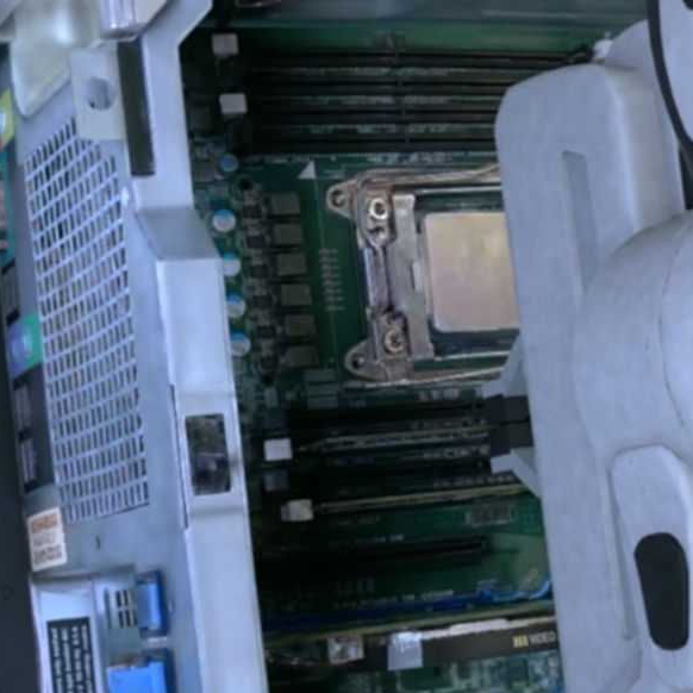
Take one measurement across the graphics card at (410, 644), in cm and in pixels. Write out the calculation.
True span: about 1.8 cm
Endpoints: (406, 609), (414, 667)
Apparent span = sqrt((414 - 406)^2 + (667 - 609)^2) = 59 px
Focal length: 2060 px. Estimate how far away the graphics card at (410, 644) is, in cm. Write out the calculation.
Depth = focal length * true span / apparent span = 2060 * 1.8 / 59 = 62.8 cm
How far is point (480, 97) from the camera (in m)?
0.741
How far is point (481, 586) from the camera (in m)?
0.712
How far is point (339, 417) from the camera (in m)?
0.694
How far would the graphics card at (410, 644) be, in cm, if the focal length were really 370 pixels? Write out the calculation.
Depth = focal length * true span / apparent span = 370 * 1.8 / 59 = 11.3 cm
